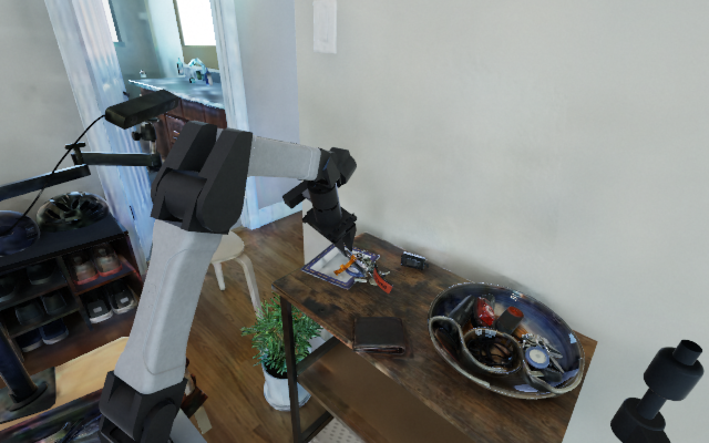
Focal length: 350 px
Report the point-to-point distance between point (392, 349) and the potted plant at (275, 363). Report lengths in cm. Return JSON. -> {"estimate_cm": 71.1}
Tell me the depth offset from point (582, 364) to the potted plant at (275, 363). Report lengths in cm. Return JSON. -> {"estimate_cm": 62.3}
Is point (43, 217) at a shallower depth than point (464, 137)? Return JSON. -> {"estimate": false}
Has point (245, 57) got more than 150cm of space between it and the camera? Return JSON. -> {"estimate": true}
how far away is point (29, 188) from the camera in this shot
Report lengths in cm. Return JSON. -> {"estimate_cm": 61.1}
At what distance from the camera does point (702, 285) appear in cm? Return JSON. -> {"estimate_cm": 56.5}
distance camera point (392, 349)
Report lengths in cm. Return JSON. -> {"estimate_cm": 65.8}
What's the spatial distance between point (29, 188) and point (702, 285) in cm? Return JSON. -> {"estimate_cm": 115.6}
